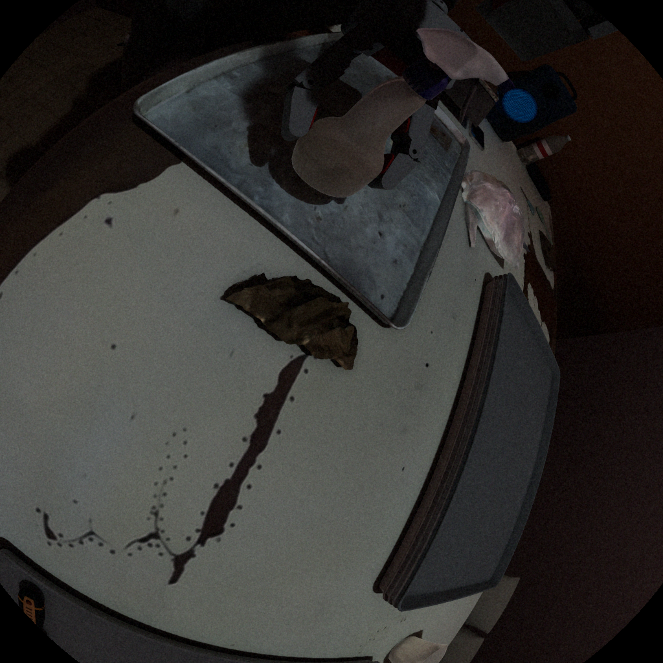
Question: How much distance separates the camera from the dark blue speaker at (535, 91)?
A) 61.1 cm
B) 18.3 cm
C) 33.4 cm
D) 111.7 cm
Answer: A)

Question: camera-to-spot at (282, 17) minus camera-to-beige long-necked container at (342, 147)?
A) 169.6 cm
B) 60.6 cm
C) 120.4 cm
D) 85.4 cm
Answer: B)

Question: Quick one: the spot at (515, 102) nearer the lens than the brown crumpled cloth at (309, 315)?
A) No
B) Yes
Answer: A)

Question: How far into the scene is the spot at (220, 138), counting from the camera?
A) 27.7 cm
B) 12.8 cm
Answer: A)

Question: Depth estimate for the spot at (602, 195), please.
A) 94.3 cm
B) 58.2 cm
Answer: A)

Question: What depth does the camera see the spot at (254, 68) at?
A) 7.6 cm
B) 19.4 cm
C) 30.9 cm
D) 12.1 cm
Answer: C)

